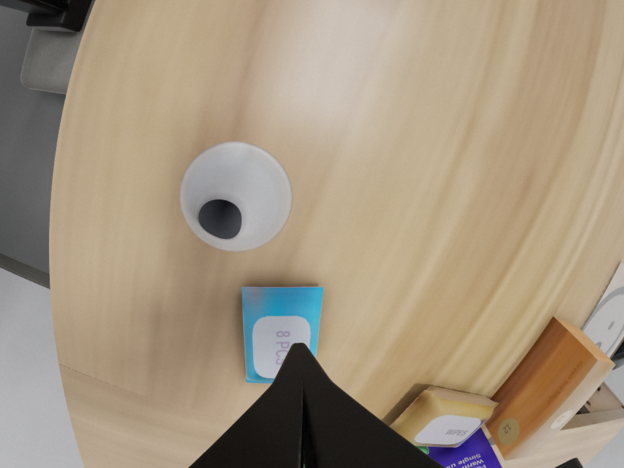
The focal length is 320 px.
how far the tan wipes packet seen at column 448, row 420 from gripper fingers
Give it in cm.

23.8 centimeters.

how far up or down should you move the gripper, in its own frame, to line up on the white round disc, in cm?

4.6 centimeters up.

What is the current distance between the fingertips and the brown cardboard box seen at column 520, row 431, in cm?

30.1 centimeters.

Robot, how far are your fingertips from pixel column 553, row 332, in cm?

29.7 centimeters.

Advance the TCP 2 centimeters along its approach direction: would it remain short of pixel column 601, row 381? Reply YES or NO.

YES.

pixel column 561, row 341 less than 50 centimeters from the end effector fingertips
Reply YES or NO.

YES.

If I want the fingers aimed exactly at pixel column 601, row 381, how do I shift them without going forward, in cm?

32.0 centimeters to the right and 12.1 centimeters down.

In which direction and by how much should the end effector translate sideways to align with the white round disc, in cm?

3.8 centimeters to the left.

